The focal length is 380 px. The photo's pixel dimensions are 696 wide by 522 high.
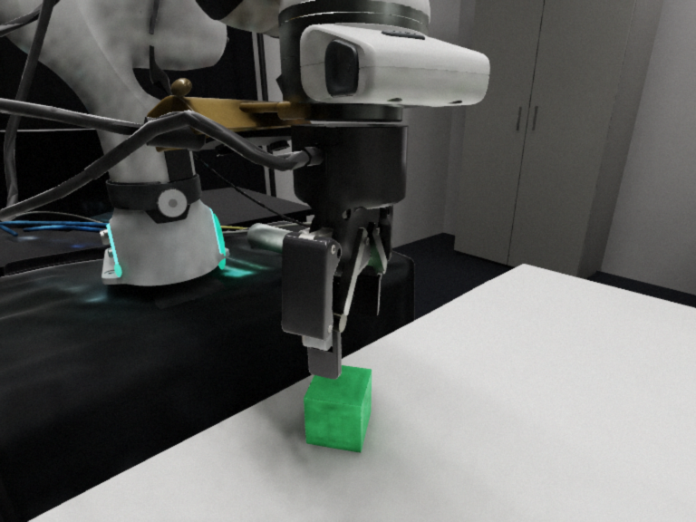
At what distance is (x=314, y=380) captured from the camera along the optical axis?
1.193 feet

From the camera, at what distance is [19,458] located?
0.321 m

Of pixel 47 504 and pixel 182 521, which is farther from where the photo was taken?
pixel 47 504

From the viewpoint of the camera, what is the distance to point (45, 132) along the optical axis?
112.2 centimetres

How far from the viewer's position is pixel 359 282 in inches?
12.96

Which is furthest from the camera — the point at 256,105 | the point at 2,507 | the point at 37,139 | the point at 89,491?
the point at 37,139

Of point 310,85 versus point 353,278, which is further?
point 353,278

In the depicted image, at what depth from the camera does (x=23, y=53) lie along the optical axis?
1383mm

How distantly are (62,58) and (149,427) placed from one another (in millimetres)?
412

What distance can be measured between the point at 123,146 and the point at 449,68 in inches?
6.43

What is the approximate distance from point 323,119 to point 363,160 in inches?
1.33

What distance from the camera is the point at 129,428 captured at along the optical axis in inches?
14.93

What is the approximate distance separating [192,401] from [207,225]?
10.58 inches

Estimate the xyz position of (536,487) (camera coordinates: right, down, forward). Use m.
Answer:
(0.157, 0.188, 0.315)

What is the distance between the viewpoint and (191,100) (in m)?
0.211

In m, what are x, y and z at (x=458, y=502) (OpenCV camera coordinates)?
(0.088, 0.194, 0.304)

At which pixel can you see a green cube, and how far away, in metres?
(334,403), 0.336 metres

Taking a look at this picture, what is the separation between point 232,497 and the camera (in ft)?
1.022
